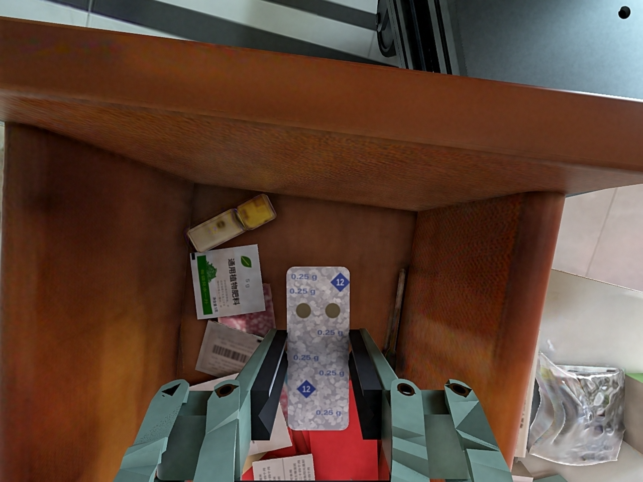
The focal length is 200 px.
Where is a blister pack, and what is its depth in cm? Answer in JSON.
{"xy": [326, 292], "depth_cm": 12.5}
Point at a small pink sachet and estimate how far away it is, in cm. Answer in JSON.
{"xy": [259, 321], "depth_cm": 18.9}
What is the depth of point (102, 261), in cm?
11.6
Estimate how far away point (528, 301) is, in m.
0.086
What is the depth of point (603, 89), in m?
0.217
